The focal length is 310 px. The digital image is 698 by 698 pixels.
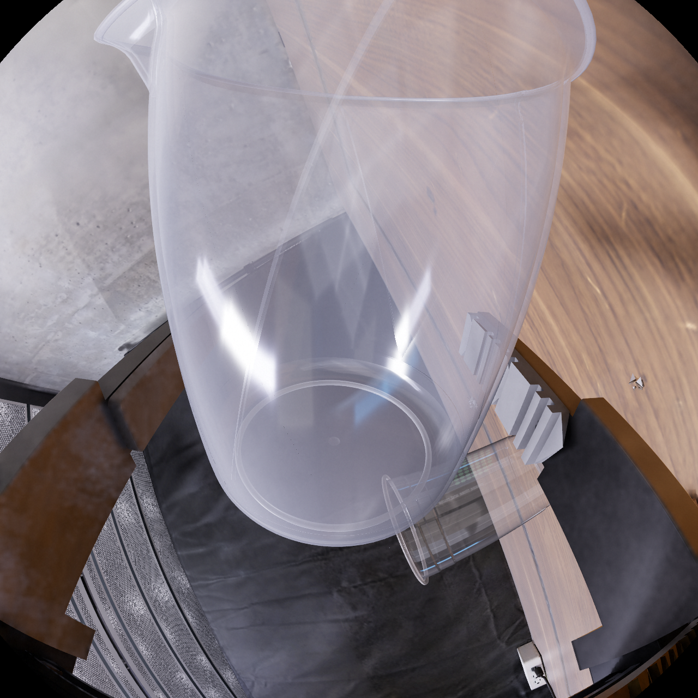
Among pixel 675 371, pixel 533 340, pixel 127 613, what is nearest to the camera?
pixel 675 371

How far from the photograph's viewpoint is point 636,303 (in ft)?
0.24

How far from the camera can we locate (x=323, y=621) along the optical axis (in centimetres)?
56.3

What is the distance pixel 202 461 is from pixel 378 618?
0.60m

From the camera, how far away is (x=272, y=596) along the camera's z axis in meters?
0.60

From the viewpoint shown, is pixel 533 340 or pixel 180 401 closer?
pixel 533 340

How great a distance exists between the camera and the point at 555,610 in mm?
243

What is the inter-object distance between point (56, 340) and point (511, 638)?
167.5cm

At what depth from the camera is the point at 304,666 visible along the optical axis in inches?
20.04

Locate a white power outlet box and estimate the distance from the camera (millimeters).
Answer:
(531,650), 393 millimeters

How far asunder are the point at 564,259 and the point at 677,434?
86mm

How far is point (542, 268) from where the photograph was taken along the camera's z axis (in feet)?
0.41

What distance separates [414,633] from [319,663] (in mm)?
273

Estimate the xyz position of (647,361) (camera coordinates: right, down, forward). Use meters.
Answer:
(0.109, 0.005, 0.076)

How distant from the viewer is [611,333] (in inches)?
3.70

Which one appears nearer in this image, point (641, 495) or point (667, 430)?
point (641, 495)

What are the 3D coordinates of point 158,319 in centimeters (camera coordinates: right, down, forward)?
(-70.8, -11.0, 100.3)

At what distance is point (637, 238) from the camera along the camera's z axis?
0.06 meters
